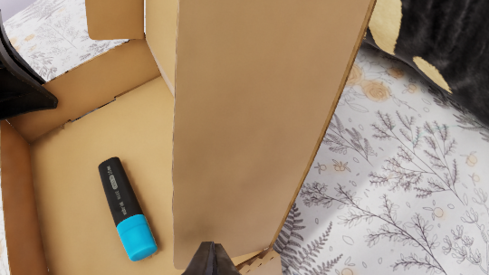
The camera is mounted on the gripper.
Quick one: lateral offset from the jaws to the point at x=134, y=255? Left 0.062 meters
To grab the point at x=408, y=85, do I steer left or right? Right
Along the line the hand is pointing, how far ahead of the fingertips does the point at x=408, y=85 lie? 0.196 meters
Give the along-axis distance from the fingertip plane to the point at x=134, y=255. 0.059 meters
